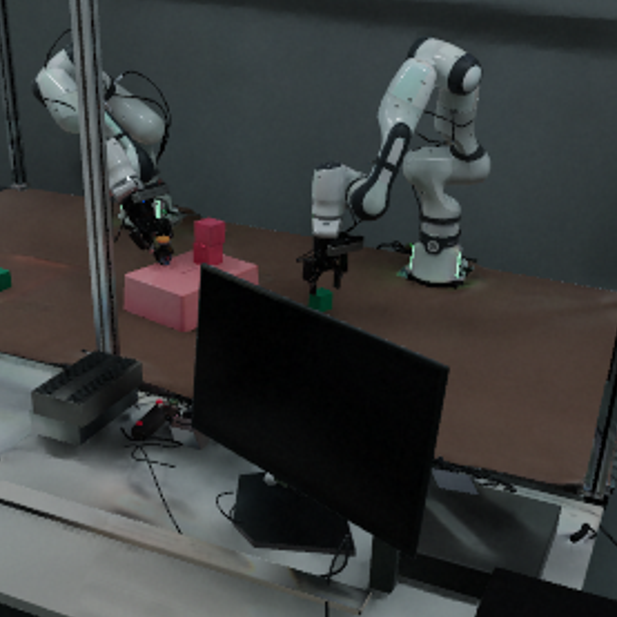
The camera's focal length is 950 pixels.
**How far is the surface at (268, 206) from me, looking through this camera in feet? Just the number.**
12.8

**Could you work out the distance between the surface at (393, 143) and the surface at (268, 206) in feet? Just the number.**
4.9

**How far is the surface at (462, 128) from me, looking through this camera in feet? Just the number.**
8.8

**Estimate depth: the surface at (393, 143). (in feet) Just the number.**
8.1

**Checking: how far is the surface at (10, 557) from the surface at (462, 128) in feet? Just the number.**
5.5

